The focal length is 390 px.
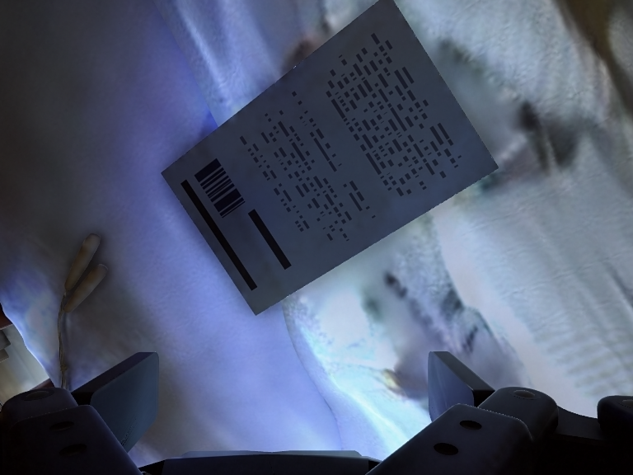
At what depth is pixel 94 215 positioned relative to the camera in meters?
0.32

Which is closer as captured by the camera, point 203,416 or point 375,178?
point 375,178

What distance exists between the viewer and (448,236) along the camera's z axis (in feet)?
0.89

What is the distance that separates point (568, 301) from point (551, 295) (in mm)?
10

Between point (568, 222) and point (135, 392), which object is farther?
point (568, 222)

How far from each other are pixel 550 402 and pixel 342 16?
0.827ft

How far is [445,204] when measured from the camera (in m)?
0.27

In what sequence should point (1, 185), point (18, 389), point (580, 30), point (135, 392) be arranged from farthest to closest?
point (18, 389)
point (1, 185)
point (580, 30)
point (135, 392)

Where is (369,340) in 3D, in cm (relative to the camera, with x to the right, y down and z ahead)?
(3.8, 7.3, 27.7)

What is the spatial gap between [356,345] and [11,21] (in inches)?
14.05

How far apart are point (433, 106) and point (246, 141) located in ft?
0.41

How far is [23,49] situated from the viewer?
30.0 cm

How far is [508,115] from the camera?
0.798 feet

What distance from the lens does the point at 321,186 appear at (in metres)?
0.27

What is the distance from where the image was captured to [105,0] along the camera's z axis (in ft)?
0.96

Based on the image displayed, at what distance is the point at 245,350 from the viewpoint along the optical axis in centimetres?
32.2

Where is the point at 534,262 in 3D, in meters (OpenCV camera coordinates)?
(0.143, 0.016, 0.256)

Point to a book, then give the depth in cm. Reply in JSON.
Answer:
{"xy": [344, 127], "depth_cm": 25.7}
